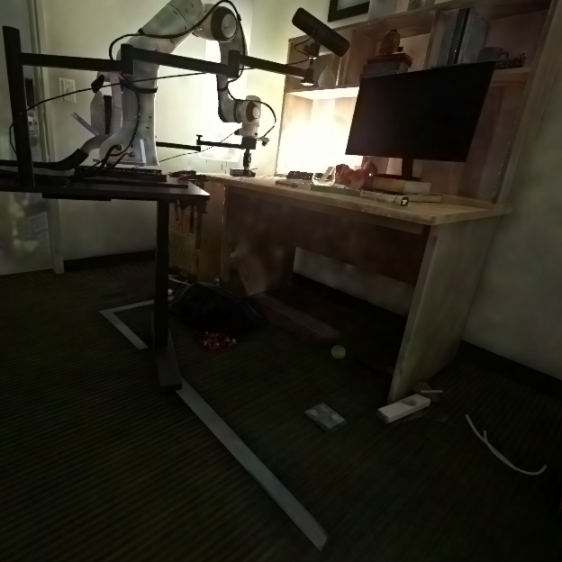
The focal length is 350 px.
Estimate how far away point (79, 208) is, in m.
2.384
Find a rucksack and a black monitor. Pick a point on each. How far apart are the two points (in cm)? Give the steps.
Rucksack: pixel (211, 309), depth ≈ 182.6 cm
Black monitor: pixel (410, 109), depth ≈ 139.2 cm
Difference across the image ≈ 118.1 cm
Depth difference = 182.6 - 139.2 = 43.4 cm
Distance = √(difference across the image² + depth difference²) = √(118.1² + 43.4²) = 125.8 cm
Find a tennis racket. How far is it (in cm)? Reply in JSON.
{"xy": [349, 192], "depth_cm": 133.2}
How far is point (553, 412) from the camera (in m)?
1.422
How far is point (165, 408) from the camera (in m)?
1.262
